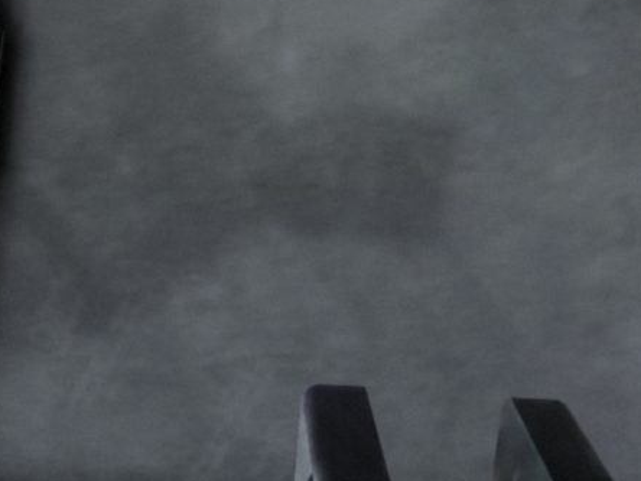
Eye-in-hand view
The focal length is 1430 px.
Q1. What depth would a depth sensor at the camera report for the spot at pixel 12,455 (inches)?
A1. 13.5 in.

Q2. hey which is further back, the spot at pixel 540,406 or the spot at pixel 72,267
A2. The spot at pixel 72,267.

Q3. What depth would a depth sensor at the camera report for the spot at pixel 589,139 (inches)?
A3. 11.6 in.

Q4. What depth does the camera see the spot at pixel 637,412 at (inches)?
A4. 13.1 in.

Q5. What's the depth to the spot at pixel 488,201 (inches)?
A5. 11.9 in.

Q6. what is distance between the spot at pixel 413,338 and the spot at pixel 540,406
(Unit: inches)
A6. 6.2 in.

